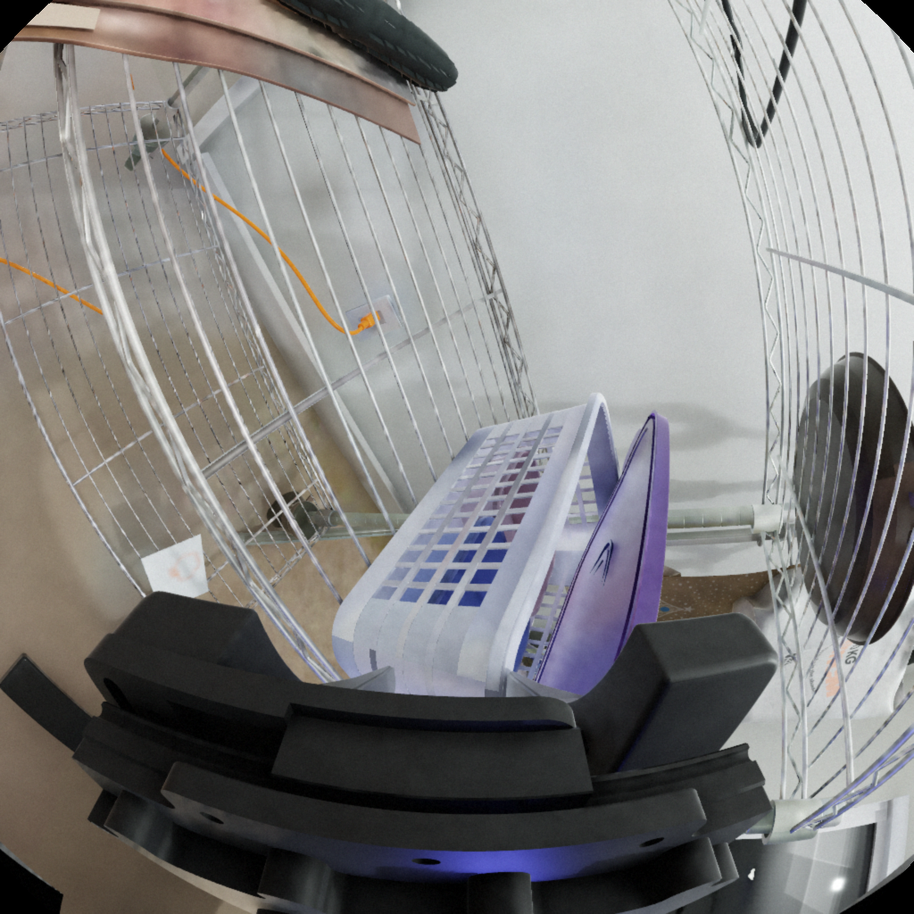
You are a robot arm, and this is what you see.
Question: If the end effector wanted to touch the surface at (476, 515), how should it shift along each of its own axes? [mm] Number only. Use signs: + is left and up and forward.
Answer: (-12, +14, +107)

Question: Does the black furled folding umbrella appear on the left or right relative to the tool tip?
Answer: left

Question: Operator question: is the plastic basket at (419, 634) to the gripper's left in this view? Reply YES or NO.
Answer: YES

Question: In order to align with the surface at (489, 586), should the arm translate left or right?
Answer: right

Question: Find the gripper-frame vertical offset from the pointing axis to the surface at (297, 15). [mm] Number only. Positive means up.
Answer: +366

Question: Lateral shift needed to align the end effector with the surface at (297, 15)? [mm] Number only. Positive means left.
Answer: +113

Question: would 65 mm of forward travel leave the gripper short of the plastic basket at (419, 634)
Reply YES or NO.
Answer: NO

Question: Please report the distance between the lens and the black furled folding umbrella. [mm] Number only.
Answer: 183

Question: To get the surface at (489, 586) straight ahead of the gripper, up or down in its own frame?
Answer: up

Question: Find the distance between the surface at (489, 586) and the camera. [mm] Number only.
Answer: 182

